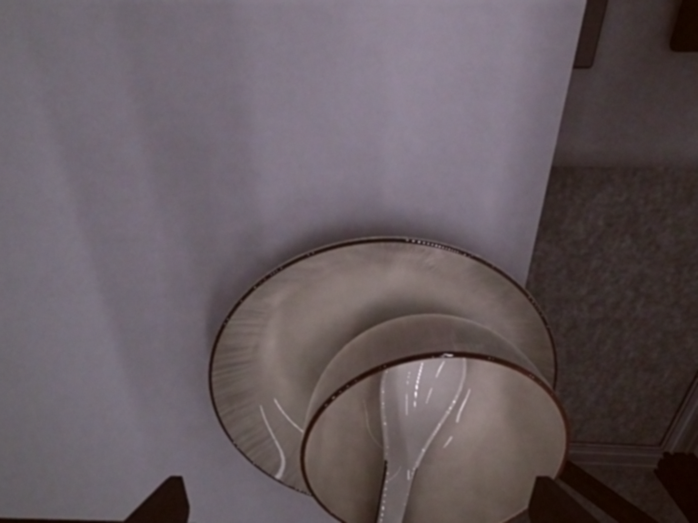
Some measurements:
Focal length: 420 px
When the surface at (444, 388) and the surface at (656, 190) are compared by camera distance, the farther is the surface at (656, 190).
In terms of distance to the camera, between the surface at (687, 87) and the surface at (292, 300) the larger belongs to the surface at (687, 87).
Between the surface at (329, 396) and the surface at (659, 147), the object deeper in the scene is the surface at (659, 147).
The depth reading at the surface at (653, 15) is five hundred thirty-one millimetres.
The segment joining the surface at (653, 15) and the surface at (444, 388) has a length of five hundred ninety-two millimetres.
